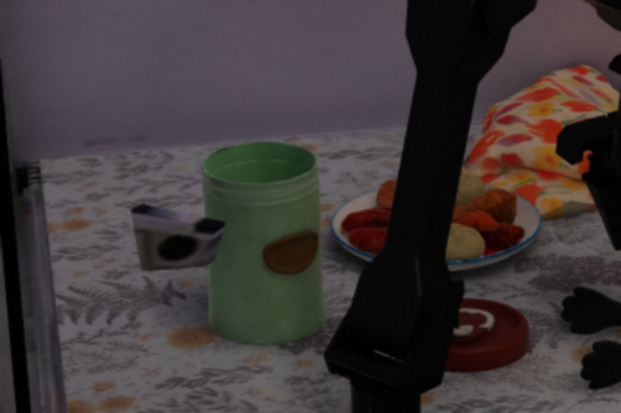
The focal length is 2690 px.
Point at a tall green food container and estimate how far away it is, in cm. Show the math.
Position in the image: (261, 246)
Opposite edges: (258, 142), (269, 344)
Span in pixels = √((269 - 258)² + (344 - 142)²) = 202 px
Real span ≈ 18.8 cm
Distance from the camera = focal length × real span / span in pixels = 2690 × 18.8 / 202 = 250.4 cm
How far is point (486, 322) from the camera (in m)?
2.42
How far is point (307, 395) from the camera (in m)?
2.34
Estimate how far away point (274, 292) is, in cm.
241.2
